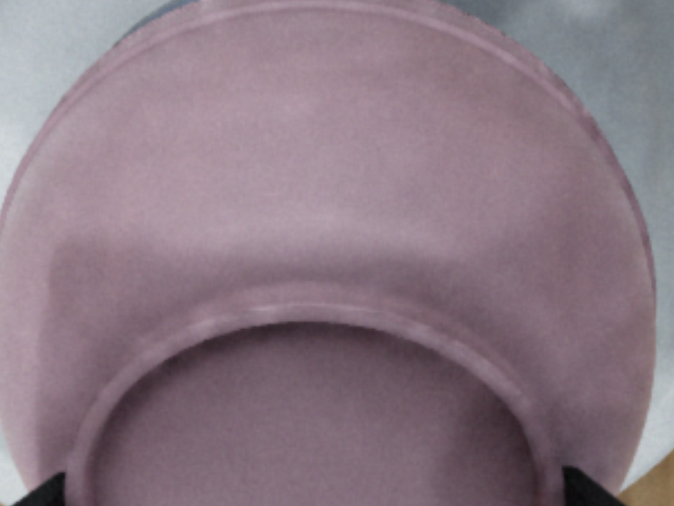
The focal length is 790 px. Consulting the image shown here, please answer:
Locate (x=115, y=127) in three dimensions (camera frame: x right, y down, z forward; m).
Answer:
(-0.031, -0.018, 0.111)

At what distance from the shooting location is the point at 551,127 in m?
0.118

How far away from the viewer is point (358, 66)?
10.9 cm

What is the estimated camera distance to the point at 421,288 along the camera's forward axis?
0.098 metres

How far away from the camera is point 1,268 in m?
0.120

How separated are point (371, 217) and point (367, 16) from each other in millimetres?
40

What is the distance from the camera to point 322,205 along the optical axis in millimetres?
97

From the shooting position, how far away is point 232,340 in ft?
0.325

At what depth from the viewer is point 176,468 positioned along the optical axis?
0.353 ft

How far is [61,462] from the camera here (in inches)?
4.34

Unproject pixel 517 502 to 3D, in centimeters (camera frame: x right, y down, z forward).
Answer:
(2.5, 3.4, 11.0)

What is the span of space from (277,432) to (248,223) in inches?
1.13
